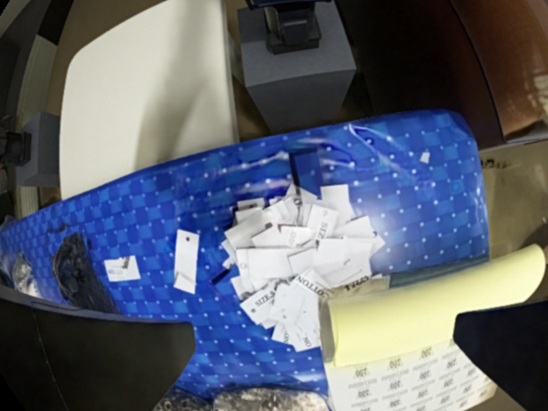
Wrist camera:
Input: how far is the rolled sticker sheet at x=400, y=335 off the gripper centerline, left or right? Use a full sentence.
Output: Lining my fingers up with the rolled sticker sheet takes a sideways move of 3.6 inches to the right.
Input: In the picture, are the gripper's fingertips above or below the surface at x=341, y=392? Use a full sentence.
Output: The gripper's fingertips appear above the surface at x=341, y=392 in the picture.
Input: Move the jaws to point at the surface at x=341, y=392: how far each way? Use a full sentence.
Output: The in-plane displacement between the gripper axis and the surface at x=341, y=392 amounts to 1.9 inches to the right and 8.6 inches down.
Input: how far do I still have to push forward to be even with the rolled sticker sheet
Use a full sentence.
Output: Counting only the direction the gripper points, the rolled sticker sheet is ahead of the jaw tips by 6.1 inches.
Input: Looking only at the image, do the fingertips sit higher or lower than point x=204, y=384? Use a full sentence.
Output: In the image, the fingertips appear higher than point x=204, y=384.
